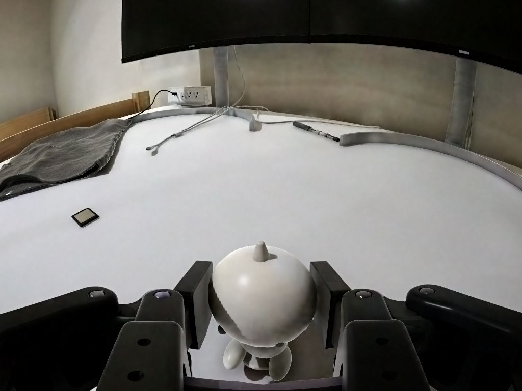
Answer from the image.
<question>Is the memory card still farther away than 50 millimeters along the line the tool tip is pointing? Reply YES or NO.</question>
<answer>YES.</answer>
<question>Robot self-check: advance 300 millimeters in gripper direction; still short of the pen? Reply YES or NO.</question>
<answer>YES.</answer>
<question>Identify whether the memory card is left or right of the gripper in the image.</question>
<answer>Looks like left.</answer>
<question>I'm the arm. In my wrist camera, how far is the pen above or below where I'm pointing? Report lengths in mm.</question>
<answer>You need 155 millimeters up.</answer>
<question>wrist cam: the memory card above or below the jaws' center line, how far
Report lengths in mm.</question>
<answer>Offset is 11 millimeters up.</answer>
